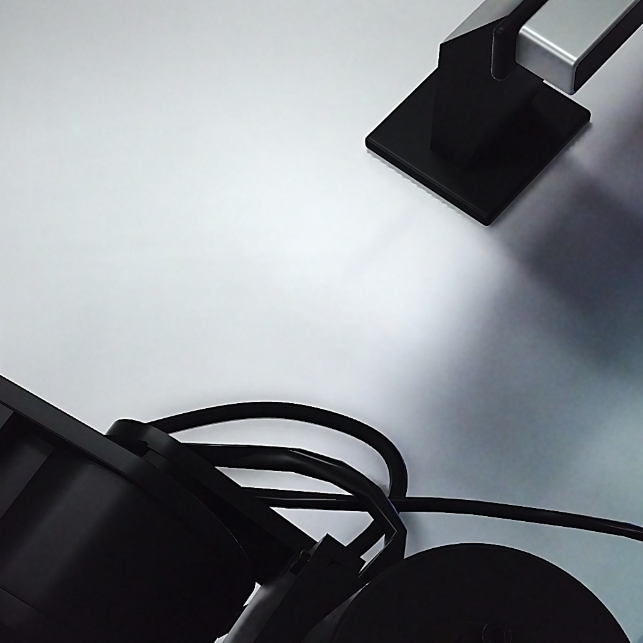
Of the spot at pixel column 587, row 45 and the spot at pixel column 91, row 49, the shallower in depth is the spot at pixel column 587, row 45.
In the real scene, the spot at pixel column 112, row 162 and the spot at pixel column 169, row 75 are separated by 47 millimetres, point to point.
Comparing the spot at pixel column 65, row 623 and the spot at pixel column 112, row 162, the smaller distance from the camera belongs to the spot at pixel column 65, row 623.
